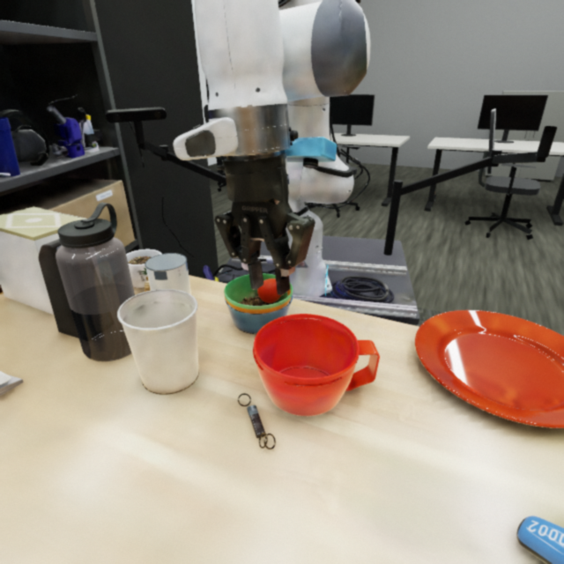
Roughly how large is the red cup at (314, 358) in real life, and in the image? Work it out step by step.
Actual size ≈ 13.9 cm
Edge pixels: (263, 384), (355, 338)
Size in pixels = √((355 - 263)² + (384 - 338)²) = 103 px
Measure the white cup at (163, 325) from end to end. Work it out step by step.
Actual size ≈ 14.7 cm
Edge pixels: (150, 290), (186, 388)
Size in pixels = √((186 - 150)² + (388 - 290)²) = 104 px
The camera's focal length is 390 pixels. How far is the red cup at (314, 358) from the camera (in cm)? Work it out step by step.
Depth = focal length · actual size / size in pixels = 390 · 13.9 / 103 = 52.6 cm
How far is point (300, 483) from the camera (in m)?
0.419
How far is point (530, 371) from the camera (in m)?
0.571
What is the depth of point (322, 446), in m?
0.461
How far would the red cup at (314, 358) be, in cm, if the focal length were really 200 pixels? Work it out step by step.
Depth = focal length · actual size / size in pixels = 200 · 13.9 / 103 = 27.0 cm
